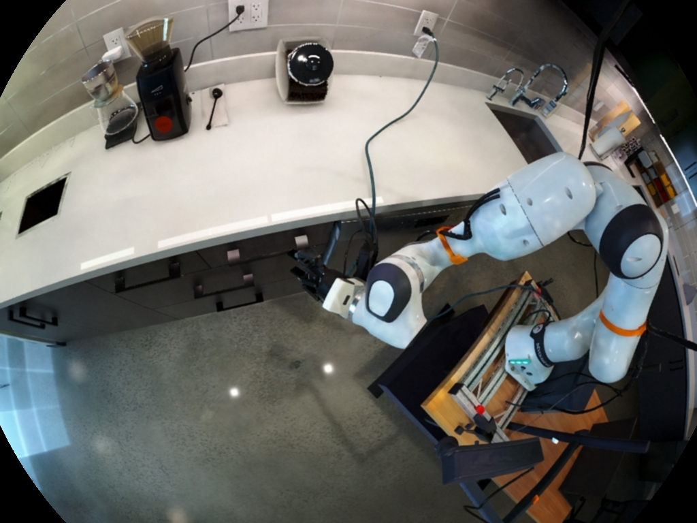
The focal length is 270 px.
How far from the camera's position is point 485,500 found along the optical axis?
20.2cm

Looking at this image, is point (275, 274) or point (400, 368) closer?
point (275, 274)

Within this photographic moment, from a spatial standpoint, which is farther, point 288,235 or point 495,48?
point 495,48

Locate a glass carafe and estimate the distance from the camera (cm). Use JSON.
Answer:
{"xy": [113, 116], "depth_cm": 47.7}

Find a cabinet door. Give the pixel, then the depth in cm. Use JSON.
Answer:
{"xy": [60, 304], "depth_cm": 51.3}

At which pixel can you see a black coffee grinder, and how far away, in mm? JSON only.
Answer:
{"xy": [164, 103], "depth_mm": 477}

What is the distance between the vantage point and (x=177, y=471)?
90.1 cm

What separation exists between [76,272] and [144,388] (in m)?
0.989

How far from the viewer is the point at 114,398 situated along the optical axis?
94.2cm

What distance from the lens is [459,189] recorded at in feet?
2.363

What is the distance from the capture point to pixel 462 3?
1.830ft

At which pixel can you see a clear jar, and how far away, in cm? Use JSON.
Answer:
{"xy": [288, 90], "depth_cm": 62.3}

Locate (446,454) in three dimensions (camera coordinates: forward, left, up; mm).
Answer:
(205, -98, -194)

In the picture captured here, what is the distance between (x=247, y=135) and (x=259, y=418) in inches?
49.25

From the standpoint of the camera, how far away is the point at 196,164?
1.902 feet

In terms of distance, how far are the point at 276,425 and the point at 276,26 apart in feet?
5.439

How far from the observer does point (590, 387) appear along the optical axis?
47.5cm

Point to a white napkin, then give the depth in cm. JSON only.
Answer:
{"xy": [208, 100], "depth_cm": 66.2}

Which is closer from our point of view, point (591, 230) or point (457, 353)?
point (591, 230)

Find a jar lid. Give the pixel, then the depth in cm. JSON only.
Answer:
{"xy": [314, 59], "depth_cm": 54.8}

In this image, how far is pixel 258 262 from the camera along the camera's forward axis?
0.780m

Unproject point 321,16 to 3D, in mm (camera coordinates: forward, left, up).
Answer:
(572, 84, 763)

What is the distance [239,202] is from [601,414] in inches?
68.42
